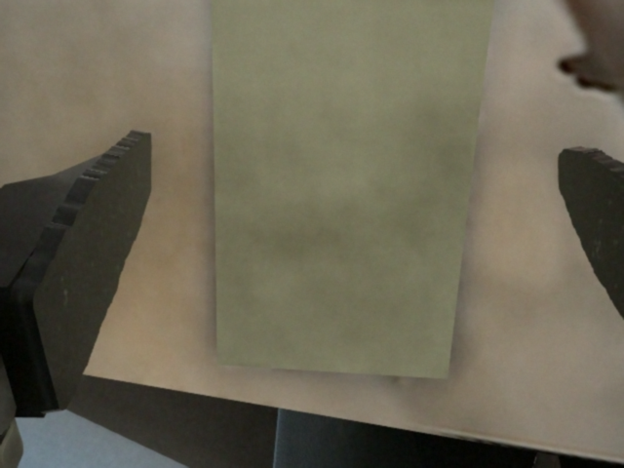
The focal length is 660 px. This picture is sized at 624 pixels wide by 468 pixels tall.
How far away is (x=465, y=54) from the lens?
0.504 ft

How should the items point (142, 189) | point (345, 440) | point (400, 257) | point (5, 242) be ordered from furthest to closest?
1. point (345, 440)
2. point (400, 257)
3. point (142, 189)
4. point (5, 242)

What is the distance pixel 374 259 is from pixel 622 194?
0.079 m

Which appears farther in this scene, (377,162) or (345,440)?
(345,440)

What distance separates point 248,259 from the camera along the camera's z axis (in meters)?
0.173

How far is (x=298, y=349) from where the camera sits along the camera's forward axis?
0.596 ft

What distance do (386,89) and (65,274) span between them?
9.7 cm

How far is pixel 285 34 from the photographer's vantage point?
152 millimetres

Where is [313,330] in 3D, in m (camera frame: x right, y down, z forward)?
(0.000, 0.026, 0.179)

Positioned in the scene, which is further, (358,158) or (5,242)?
(358,158)

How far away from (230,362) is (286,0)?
97 mm

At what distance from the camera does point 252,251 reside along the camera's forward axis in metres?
0.172

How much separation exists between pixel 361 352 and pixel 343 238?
0.034 m

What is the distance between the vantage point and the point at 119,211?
4.15 inches

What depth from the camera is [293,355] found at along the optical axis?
0.598ft

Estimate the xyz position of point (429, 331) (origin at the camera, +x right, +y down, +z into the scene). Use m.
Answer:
(0.032, 0.027, 0.178)

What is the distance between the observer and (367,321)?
0.178 m

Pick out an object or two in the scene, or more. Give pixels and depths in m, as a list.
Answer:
- rectangular card [373,274]: 0.173 m
